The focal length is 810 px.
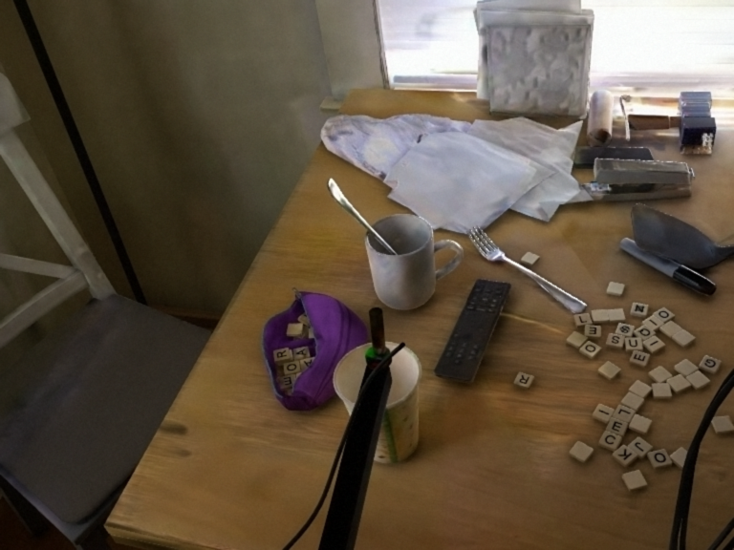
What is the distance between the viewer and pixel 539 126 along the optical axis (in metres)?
1.282

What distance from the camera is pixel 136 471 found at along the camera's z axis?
91.2 centimetres

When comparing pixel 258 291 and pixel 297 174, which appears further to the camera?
pixel 297 174

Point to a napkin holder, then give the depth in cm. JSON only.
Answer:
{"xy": [549, 43], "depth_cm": 123.7}

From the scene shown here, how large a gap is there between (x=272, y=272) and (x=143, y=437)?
413 millimetres

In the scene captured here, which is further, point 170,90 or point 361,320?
point 170,90

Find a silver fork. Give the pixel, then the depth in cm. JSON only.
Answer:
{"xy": [564, 296], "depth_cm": 101.6}

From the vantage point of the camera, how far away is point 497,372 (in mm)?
946

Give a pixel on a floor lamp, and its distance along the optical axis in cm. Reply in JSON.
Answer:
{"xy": [102, 203], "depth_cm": 168.5}

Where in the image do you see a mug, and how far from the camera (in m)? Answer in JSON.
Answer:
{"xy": [415, 277], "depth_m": 0.991}

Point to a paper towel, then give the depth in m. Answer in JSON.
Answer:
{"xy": [477, 188], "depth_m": 1.167}

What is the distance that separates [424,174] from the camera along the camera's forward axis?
1210 mm

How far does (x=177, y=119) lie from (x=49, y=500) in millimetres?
821

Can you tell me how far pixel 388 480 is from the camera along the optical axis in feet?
2.816

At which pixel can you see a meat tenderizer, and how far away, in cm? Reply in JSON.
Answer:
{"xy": [687, 118], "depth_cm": 119.1}

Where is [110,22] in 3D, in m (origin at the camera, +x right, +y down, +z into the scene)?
(-0.503, -0.496, 1.599)

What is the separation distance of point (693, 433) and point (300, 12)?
99.6cm

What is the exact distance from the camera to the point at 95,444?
133.8 cm

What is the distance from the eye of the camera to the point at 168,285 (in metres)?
2.126

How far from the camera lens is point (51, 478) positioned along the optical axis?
51.27 inches

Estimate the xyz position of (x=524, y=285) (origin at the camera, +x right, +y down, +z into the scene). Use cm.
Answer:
(20.2, 1.4, 104.6)

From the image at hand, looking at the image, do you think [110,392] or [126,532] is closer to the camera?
[126,532]

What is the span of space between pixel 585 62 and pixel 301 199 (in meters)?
0.480
